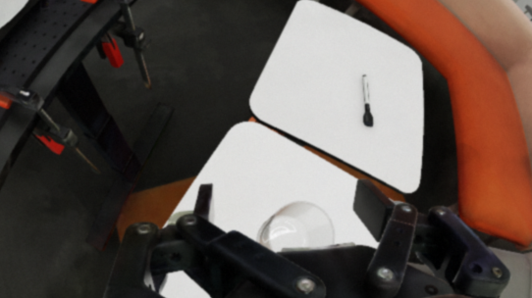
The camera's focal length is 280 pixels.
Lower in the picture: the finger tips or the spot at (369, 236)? the spot at (369, 236)
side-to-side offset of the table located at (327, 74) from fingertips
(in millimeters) 160 mm to the right
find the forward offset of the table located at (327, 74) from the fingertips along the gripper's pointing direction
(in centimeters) 37.5 cm
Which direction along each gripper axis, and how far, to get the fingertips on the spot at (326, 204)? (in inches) 4.6 in to the right, 5.0 in down, 8.0 in forward
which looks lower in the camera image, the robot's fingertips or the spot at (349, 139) the robot's fingertips
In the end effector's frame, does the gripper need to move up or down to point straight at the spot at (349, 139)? down
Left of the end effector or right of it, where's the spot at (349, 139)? right
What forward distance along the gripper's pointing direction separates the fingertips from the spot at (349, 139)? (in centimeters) 28.2 cm
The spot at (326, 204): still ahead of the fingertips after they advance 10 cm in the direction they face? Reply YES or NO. YES
